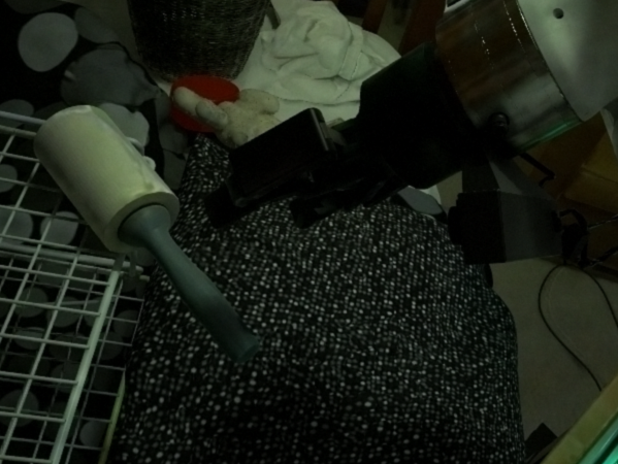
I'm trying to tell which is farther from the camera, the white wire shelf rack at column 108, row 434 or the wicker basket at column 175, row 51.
wicker basket
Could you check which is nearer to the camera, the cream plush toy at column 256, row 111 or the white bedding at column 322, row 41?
cream plush toy
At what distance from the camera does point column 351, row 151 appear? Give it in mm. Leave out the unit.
379
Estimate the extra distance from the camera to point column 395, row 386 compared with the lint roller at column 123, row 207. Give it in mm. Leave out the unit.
197
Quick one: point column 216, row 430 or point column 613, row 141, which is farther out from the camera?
point column 216, row 430
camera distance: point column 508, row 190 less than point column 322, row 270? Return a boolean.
true
